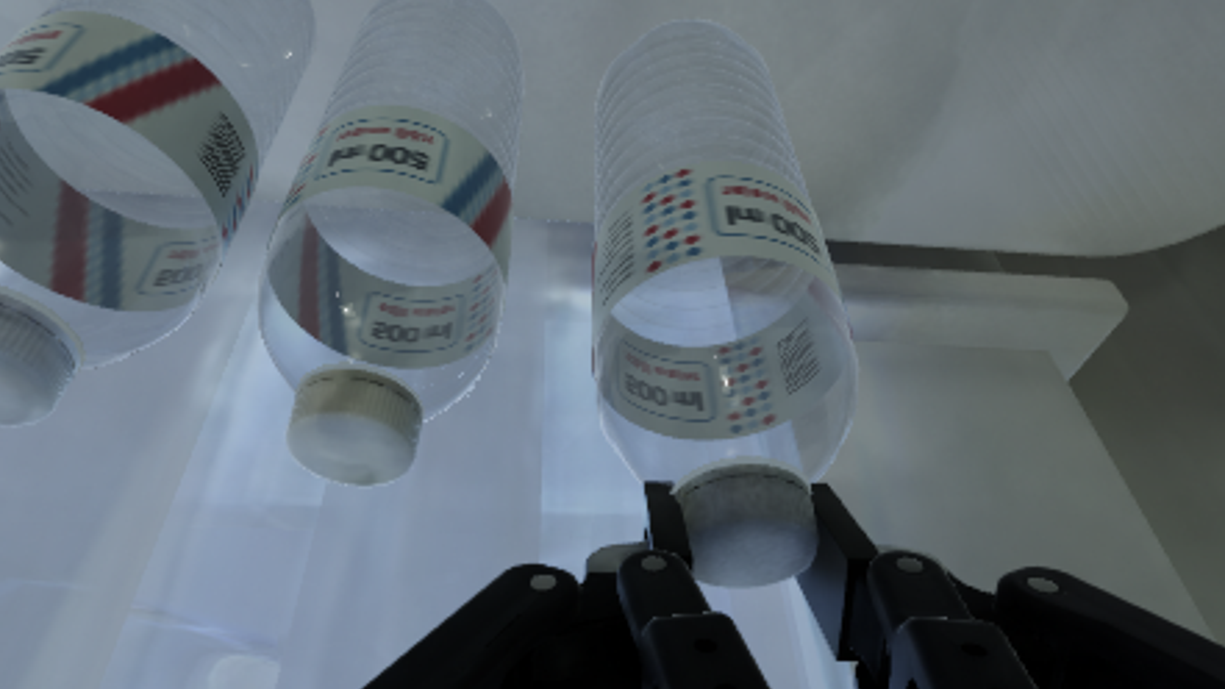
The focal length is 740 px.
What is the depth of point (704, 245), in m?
0.17
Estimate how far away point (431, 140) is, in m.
0.20
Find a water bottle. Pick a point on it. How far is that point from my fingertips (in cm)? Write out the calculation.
Where the fingertips would meet: pixel (731, 521), depth: about 16.9 cm
Water bottle: pixel (754, 312), depth: about 15.2 cm
Forward = object depth - fingertip depth = 15.2 - 16.9 = -1.7 cm
Right of the fingertips: about 0.1 cm
Down from the fingertips: about -4.5 cm
Distance = sqrt(forward^2 + right^2 + down^2) = sqrt((-1.7)^2 + 0.1^2 + (-4.5)^2) = 4.8 cm
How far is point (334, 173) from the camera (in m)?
0.18
